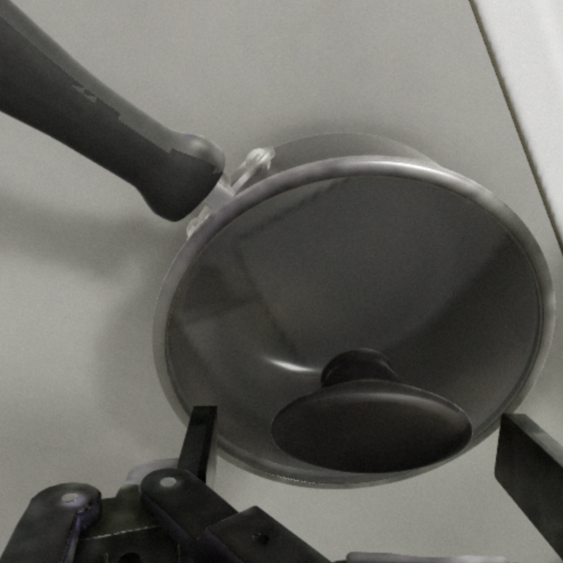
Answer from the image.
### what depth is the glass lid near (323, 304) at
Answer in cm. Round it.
17 cm

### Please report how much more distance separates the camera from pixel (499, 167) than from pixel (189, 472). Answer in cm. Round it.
13 cm

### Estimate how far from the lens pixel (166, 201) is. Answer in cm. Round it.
16 cm

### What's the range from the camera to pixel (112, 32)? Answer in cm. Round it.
21 cm

